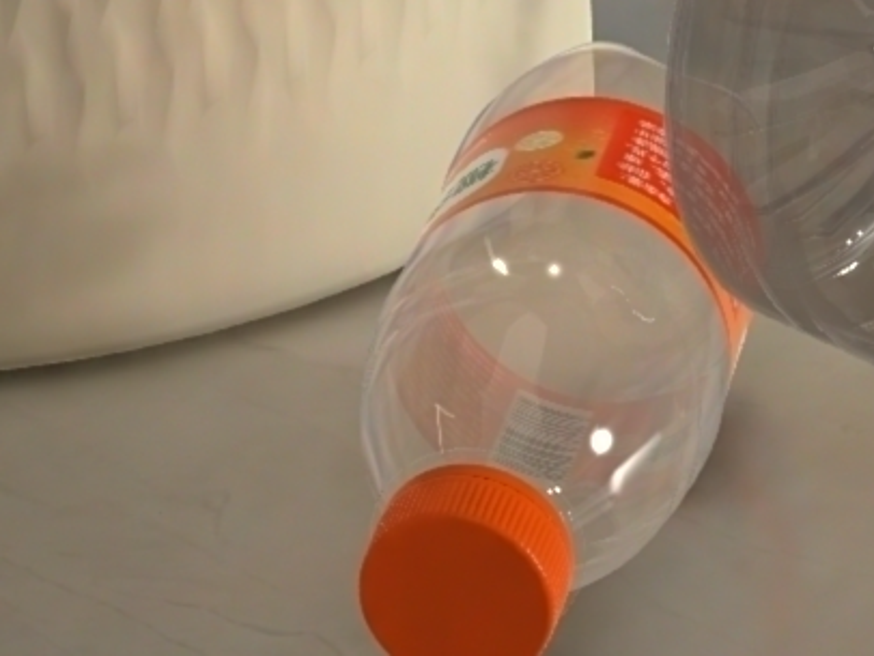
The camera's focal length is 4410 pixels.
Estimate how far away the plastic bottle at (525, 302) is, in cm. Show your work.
True size ≈ 5.4 cm
Opposite edges: (411, 253), (727, 390)
Apparent size = √((727 − 411)² + (390 − 253)²) = 344 px
Depth = focal length × true size ÷ apparent size = 4410 × 5.4 ÷ 344 = 69.2 cm
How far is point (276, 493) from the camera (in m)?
0.74
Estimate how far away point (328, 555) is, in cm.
71.1
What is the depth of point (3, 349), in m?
0.80
